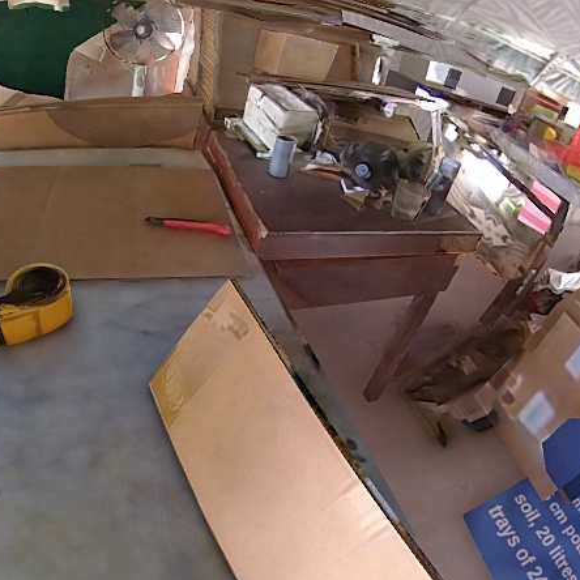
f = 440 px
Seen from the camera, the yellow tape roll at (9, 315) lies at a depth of 56 centimetres.
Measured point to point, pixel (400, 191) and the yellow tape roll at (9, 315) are 88 centimetres apart.
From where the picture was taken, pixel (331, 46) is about 118 centimetres away.
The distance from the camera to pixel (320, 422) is 41 centimetres.
